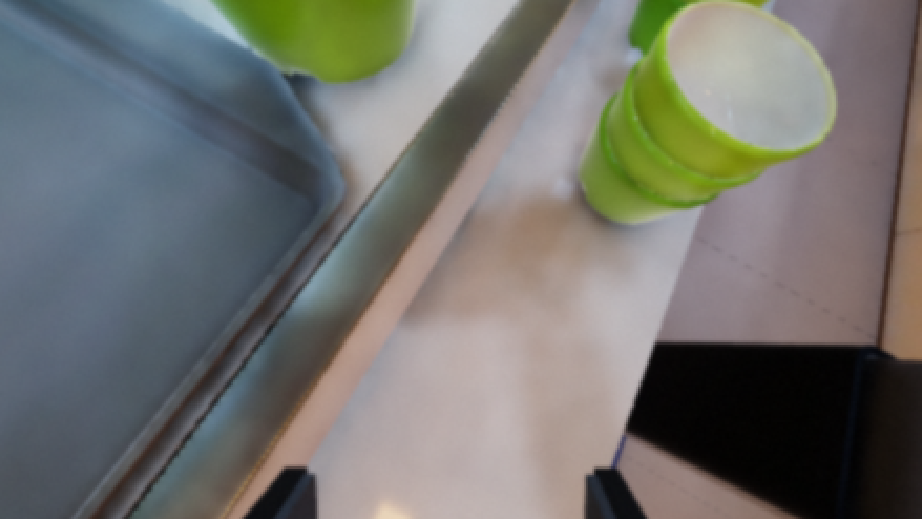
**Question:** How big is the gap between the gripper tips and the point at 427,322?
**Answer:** 165 millimetres

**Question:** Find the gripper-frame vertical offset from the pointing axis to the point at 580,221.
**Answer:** up: 81 millimetres

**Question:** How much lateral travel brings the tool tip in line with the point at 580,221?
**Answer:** right: 100 millimetres

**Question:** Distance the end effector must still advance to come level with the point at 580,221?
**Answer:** 210 millimetres

